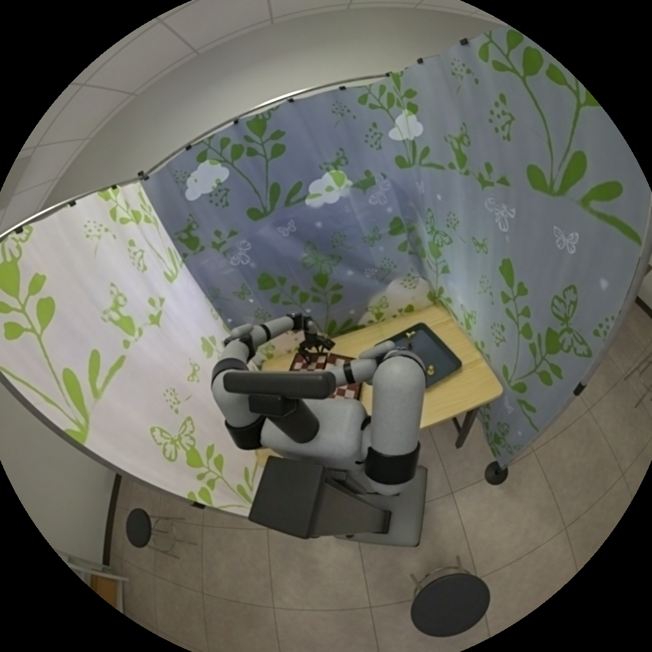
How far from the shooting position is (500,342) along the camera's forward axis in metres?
0.703

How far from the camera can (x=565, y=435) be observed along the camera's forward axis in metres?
0.915

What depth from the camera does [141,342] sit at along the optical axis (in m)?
0.523

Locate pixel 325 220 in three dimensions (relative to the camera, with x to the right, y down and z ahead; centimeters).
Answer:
(-0.1, -40.3, 87.0)

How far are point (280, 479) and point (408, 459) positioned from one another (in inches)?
8.16

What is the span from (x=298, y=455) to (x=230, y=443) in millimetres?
492

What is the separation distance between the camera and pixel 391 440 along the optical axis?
1.076 ft

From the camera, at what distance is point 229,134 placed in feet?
2.007

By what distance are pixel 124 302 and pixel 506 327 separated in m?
1.135

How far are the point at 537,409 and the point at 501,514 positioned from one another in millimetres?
921

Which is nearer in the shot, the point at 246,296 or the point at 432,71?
the point at 432,71

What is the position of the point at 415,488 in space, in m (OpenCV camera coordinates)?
(0.470, 0.852, 1.020)

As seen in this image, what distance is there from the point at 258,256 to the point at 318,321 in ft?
1.376

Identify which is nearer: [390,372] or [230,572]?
[390,372]

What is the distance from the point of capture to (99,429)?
0.313m

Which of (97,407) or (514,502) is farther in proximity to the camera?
(514,502)

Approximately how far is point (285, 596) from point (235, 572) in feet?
1.315

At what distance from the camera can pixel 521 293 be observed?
0.511 meters

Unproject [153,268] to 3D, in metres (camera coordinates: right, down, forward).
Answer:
(-0.557, -0.186, 0.631)

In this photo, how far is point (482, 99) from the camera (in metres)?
0.295

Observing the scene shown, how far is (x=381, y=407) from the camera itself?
1.102 ft

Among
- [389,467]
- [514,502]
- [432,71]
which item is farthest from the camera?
[514,502]

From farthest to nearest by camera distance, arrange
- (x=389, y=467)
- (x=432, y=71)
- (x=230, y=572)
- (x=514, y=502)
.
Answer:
(x=230, y=572) > (x=514, y=502) > (x=432, y=71) > (x=389, y=467)
